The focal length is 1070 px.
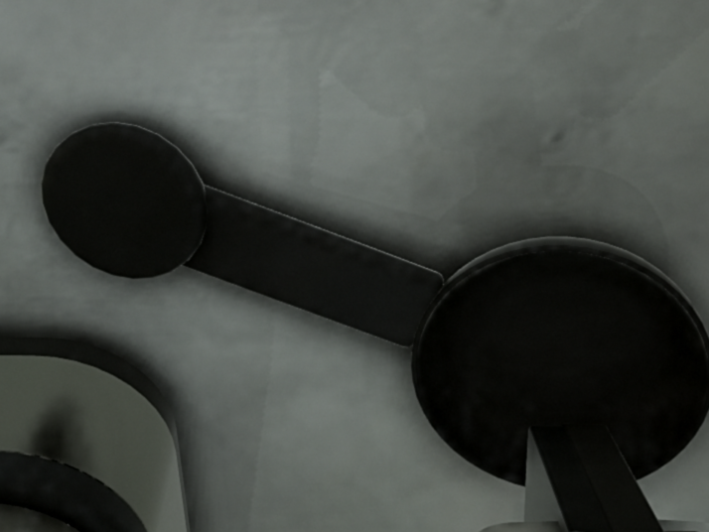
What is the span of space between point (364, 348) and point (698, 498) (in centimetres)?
8.0

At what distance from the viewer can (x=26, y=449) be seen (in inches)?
6.82

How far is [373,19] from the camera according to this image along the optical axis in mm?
167

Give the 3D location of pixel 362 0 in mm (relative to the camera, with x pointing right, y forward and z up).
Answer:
(1, 165, 41)

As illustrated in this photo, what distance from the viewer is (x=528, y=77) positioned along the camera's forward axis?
172 millimetres

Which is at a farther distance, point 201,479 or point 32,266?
point 201,479

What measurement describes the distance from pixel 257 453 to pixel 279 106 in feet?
0.256

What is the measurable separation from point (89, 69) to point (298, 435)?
8.5 centimetres

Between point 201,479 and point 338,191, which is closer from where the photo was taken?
point 338,191

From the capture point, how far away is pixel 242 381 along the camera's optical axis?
0.683 ft

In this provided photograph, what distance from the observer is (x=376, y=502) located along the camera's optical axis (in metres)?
0.226

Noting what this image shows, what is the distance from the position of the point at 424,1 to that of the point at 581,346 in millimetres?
70

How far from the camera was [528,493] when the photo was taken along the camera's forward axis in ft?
0.533

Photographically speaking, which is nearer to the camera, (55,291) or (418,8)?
(418,8)

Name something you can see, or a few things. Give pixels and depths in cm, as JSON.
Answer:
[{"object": "black coffee scoop", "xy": [639, 333], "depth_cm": 19.1}]

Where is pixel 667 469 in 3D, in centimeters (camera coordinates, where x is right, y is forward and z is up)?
(6.4, 21.9, -4.2)

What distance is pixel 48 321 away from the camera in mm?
201

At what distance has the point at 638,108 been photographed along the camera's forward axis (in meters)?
0.174
